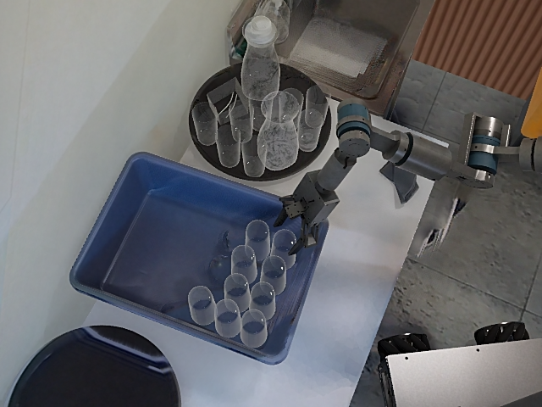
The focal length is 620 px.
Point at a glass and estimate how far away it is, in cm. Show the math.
Pixel: (306, 135)
Opposite edges: (297, 129), (320, 130)
Apparent size = sqrt((320 - 297)^2 + (130 - 129)^2) = 23 px
Actual size ≈ 5.8 cm
Distance from the camera = focal length * actual size / apparent size = 620 * 5.8 / 23 = 156.3 cm
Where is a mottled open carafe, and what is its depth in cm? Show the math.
Pixel: (279, 141)
Opposite edges: (260, 130), (296, 130)
Apparent size = 296 - 260 = 36 px
Actual size ≈ 9.0 cm
Distance from the camera = focal length * actual size / apparent size = 620 * 9.0 / 36 = 155.0 cm
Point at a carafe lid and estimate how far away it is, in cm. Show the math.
Pixel: (260, 33)
Opposite edges: (250, 21), (270, 41)
Apparent size = sqrt((270 - 250)^2 + (41 - 21)^2) = 28 px
Actual size ≈ 6.9 cm
Distance from the camera = focal length * actual size / apparent size = 620 * 6.9 / 28 = 152.8 cm
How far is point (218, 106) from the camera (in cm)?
171.7
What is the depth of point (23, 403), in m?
1.371
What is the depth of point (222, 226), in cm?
156.4
